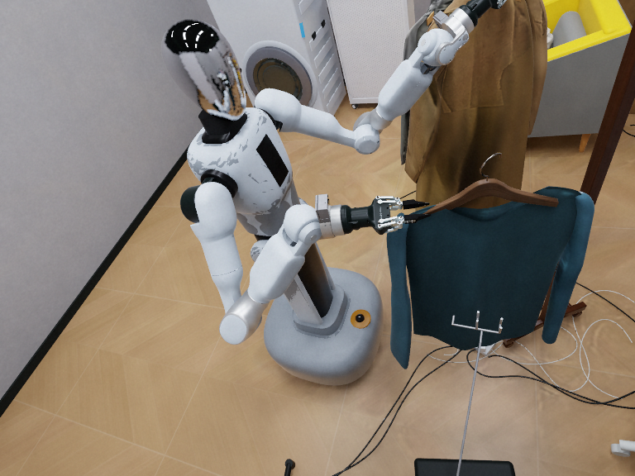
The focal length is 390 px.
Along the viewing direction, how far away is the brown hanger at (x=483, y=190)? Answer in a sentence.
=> The brown hanger at (x=483, y=190) appears at a camera distance of 0.80 m.
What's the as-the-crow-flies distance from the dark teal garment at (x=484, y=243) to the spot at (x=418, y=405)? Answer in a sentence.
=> The dark teal garment at (x=484, y=243) and the spot at (x=418, y=405) are 1.08 m apart.
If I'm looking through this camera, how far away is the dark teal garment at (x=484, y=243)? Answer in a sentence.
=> The distance between the lens and the dark teal garment at (x=484, y=243) is 0.92 m.
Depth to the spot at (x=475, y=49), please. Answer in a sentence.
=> The camera depth at the spot at (x=475, y=49) is 1.32 m.
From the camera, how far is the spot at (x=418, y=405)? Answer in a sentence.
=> Along the camera's viewing axis, the spot at (x=418, y=405) is 1.72 m out.
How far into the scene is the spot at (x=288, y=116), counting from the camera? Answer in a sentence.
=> From where the picture was taken, the spot at (x=288, y=116) is about 1.21 m away.
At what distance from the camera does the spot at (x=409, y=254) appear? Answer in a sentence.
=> Along the camera's viewing axis, the spot at (x=409, y=254) is 1.02 m out.
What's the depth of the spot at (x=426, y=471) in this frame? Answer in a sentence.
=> The photo places the spot at (x=426, y=471) at a depth of 0.98 m.
